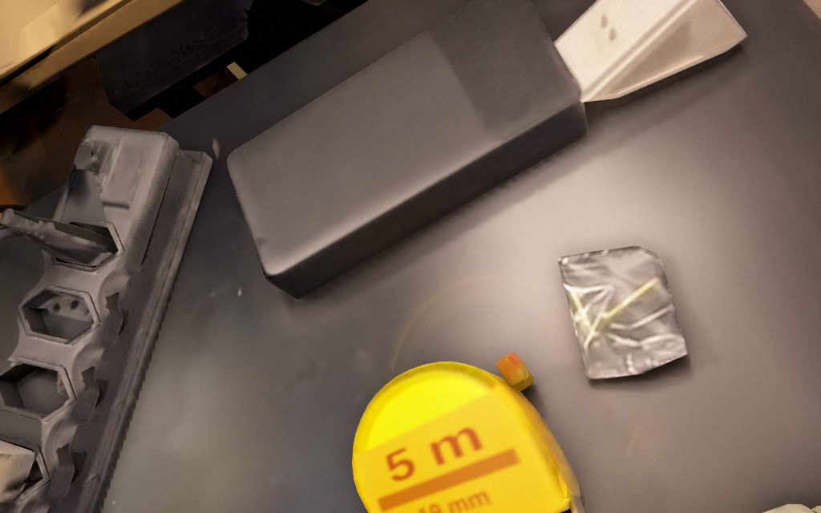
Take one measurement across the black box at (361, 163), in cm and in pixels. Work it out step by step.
Actual size ≈ 14.7 cm
Edge pixels: (248, 229), (557, 51)
Size in pixels = √((557 − 248)² + (229 − 51)²) = 357 px
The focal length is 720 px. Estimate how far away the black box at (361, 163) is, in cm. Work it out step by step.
Depth = focal length × actual size ÷ size in pixels = 720 × 14.7 ÷ 357 = 29.6 cm
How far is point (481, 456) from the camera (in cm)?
24.3
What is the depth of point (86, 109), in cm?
94.7
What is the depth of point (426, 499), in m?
0.244
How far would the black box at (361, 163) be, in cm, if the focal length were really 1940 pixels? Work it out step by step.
Depth = focal length × actual size ÷ size in pixels = 1940 × 14.7 ÷ 357 = 79.9 cm
